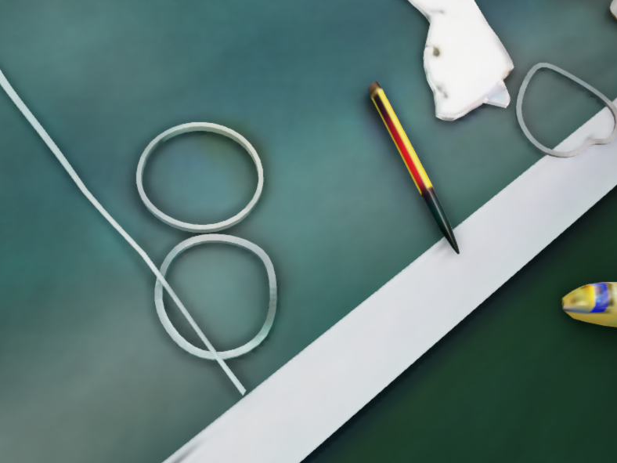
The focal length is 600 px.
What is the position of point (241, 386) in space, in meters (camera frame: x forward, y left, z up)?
(0.350, 0.039, -0.091)

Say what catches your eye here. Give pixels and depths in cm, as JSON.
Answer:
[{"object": "crumpled white cloth", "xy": [476, 65], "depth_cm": 45.5}, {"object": "grey ring", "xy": [261, 252], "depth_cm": 38.3}, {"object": "grey rubber band", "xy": [593, 92], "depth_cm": 46.2}]

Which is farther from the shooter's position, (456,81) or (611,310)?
(456,81)

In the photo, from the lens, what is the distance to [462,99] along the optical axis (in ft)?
1.45

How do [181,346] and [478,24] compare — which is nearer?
[181,346]

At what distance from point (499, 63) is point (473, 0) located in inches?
2.41

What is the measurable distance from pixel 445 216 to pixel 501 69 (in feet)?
0.45

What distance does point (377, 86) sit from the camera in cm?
42.9

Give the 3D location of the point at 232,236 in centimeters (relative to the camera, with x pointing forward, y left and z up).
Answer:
(38.5, 4.9, -0.3)

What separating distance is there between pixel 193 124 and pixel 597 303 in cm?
29.3

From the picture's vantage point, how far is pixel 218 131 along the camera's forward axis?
41.3 cm

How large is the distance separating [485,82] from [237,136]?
7.53 inches

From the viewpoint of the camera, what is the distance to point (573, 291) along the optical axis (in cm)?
41.1

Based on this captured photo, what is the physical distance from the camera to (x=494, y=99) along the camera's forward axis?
44.8 cm

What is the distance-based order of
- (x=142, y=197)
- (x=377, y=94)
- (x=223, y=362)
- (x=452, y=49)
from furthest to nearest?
(x=452, y=49), (x=377, y=94), (x=142, y=197), (x=223, y=362)

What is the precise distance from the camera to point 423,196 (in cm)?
41.2

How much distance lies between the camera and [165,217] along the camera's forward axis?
0.38 meters

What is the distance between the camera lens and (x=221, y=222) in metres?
0.39
